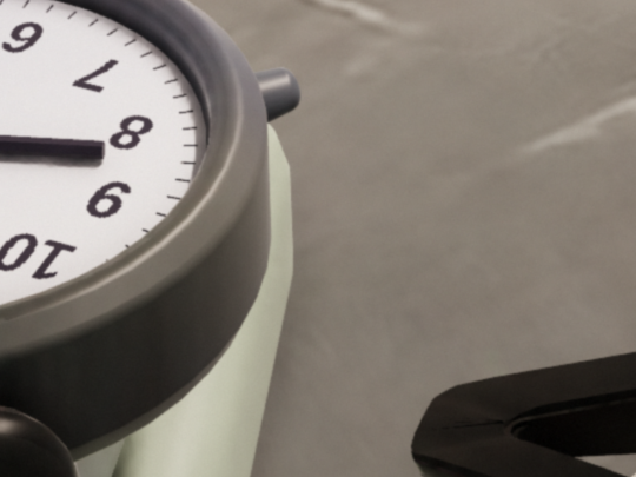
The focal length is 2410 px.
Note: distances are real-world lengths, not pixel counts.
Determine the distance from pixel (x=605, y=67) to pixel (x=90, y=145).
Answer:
approximately 8.0 inches
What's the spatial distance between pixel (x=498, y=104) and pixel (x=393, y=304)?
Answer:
approximately 2.7 inches
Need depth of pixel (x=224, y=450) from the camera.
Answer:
approximately 15.8 inches
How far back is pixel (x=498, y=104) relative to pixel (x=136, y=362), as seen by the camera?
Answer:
approximately 7.4 inches
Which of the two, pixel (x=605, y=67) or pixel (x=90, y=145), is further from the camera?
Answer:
pixel (x=605, y=67)
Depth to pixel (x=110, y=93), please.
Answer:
approximately 14.6 inches
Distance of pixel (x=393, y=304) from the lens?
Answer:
approximately 18.7 inches
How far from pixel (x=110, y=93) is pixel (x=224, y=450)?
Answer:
approximately 2.6 inches
